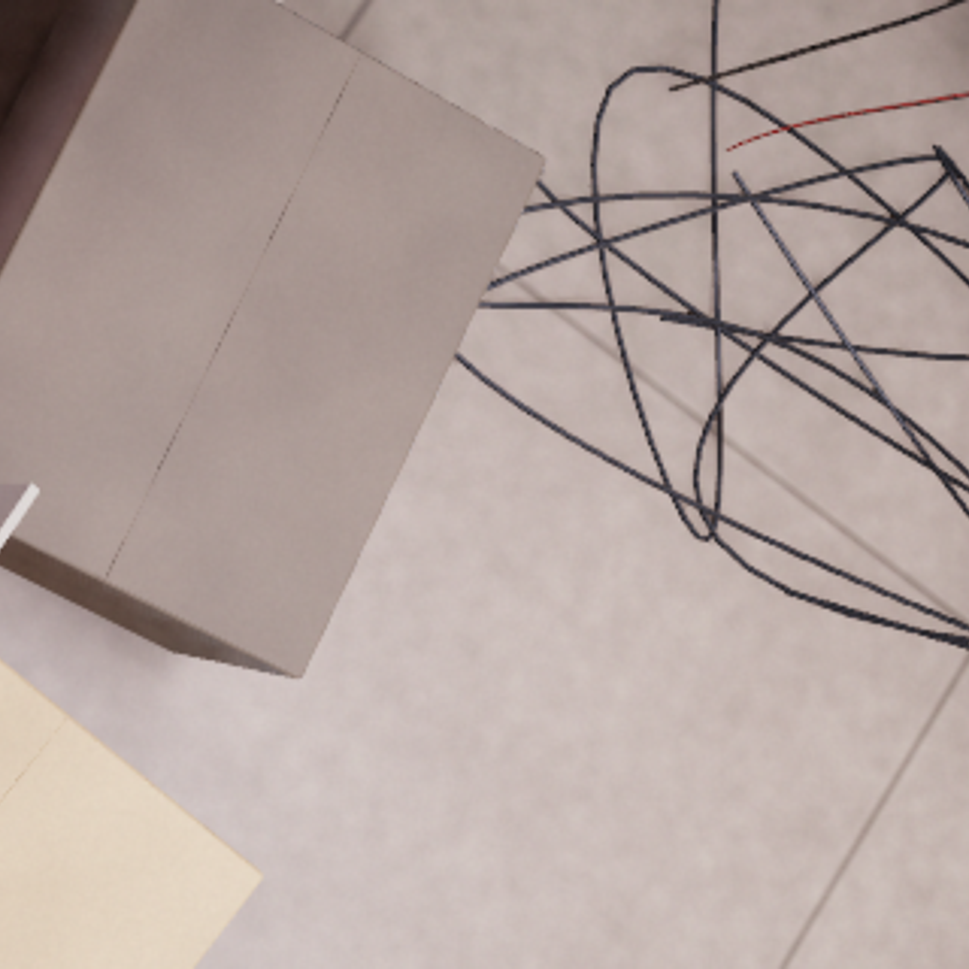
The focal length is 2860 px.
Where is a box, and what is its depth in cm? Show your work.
Location: (249, 267)
Edge pixels: (57, 592), (333, 35)
Span in the image = √((333 − 57)² + (592 − 35)²) = 622 px
Real span ≈ 53.3 cm
Depth = focal length × real span ÷ span in the image = 2860 × 53.3 ÷ 622 = 245.1 cm
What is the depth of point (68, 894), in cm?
224.9
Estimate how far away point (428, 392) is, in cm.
243.0
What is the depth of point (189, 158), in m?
2.363
